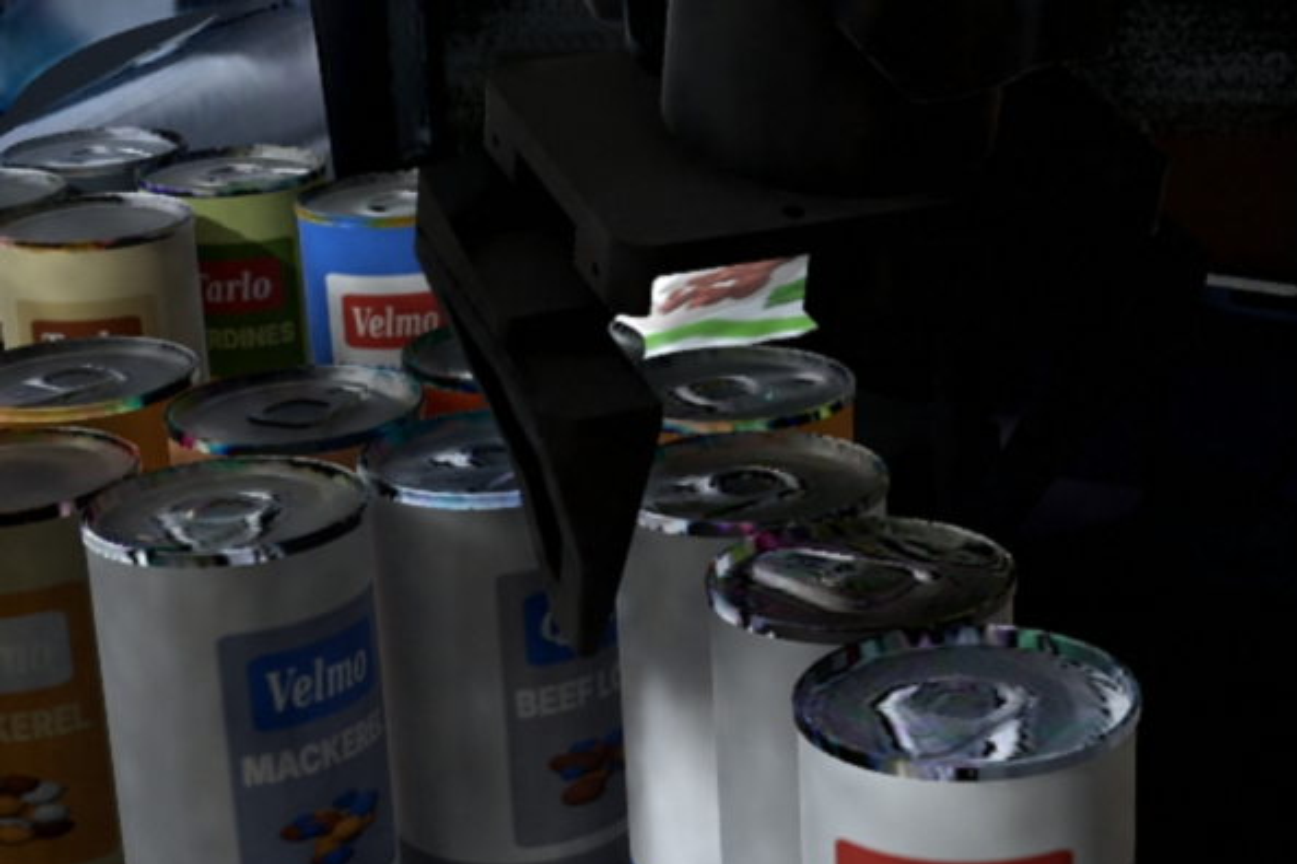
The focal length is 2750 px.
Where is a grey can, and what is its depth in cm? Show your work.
Position in the image: (224, 711)
Edge pixels: (107, 718), (384, 693)
Span in the image = √((384 − 107)² + (718 − 693)²) = 278 px
True span ≈ 5.1 cm
Depth = focal length × true span ÷ span in the image = 2750 × 5.1 ÷ 278 = 50.4 cm
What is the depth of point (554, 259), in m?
0.462
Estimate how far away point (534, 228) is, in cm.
46.9
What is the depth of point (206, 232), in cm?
75.6
